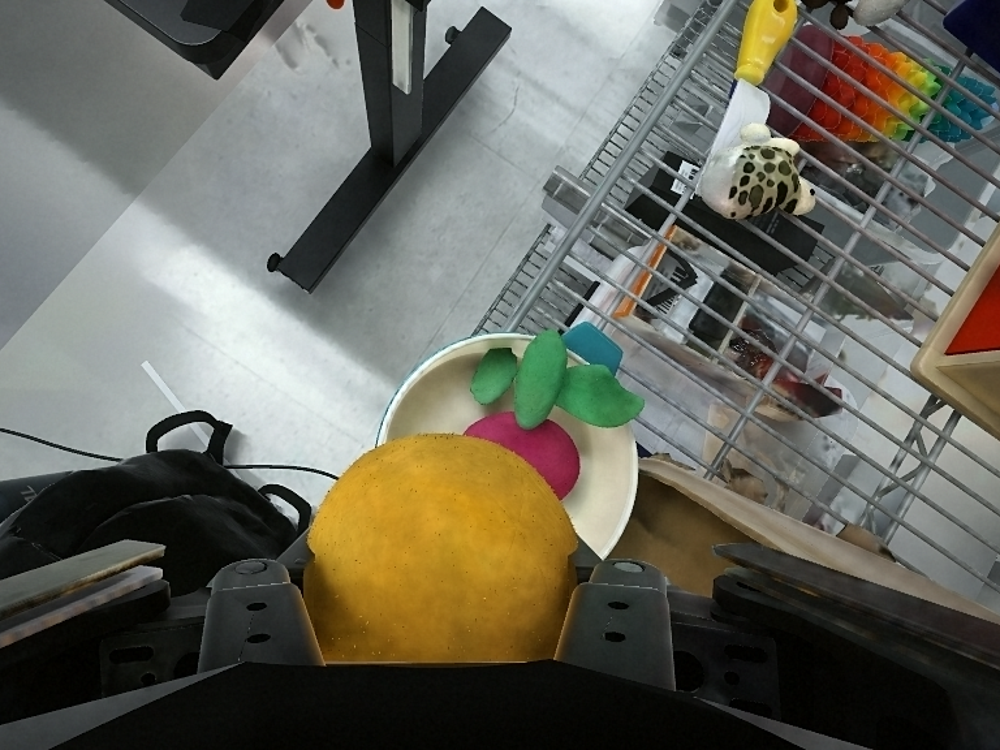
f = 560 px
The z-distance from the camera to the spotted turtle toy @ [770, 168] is 31.2 cm.
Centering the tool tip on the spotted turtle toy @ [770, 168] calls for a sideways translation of 18.4 cm right.
